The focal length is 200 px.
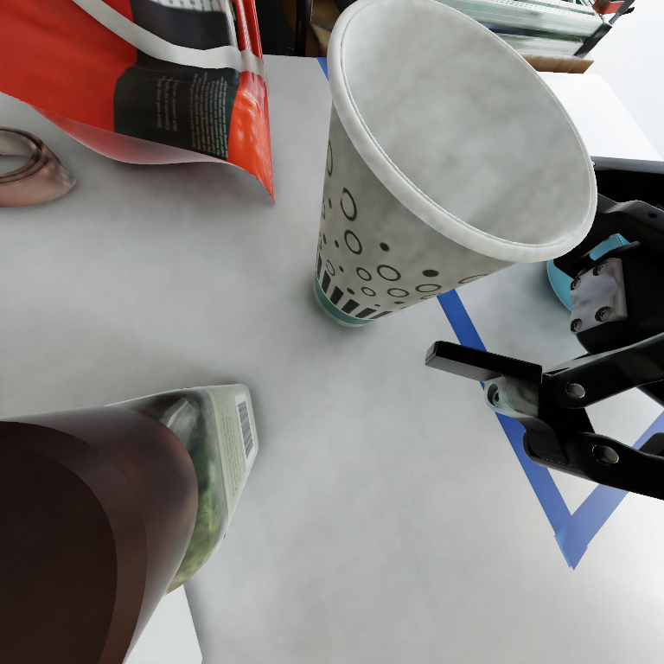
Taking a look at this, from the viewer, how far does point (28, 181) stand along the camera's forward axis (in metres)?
0.12

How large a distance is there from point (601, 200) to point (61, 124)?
27.1 cm

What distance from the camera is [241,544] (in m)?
0.11

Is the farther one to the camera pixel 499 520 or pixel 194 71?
pixel 499 520

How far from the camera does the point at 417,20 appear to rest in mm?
61

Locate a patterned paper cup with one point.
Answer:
(471, 182)

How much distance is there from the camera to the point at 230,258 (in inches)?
5.80

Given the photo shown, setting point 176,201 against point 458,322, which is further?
point 458,322

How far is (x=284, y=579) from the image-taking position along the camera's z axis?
0.373 ft

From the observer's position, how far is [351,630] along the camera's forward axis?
0.12 meters

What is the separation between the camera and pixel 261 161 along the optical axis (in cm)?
14.4

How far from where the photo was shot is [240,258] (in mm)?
149

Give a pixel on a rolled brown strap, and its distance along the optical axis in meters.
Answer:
[49,181], 0.122 meters

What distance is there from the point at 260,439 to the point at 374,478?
8.1 centimetres

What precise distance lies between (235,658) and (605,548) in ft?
0.92

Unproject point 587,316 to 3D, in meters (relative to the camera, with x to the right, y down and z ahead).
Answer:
(0.113, -0.007, 0.089)

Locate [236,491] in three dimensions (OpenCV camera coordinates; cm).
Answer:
(-3.1, 5.2, 6.7)

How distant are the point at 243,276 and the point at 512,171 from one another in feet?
0.50

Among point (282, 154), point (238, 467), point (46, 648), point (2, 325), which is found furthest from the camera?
point (282, 154)
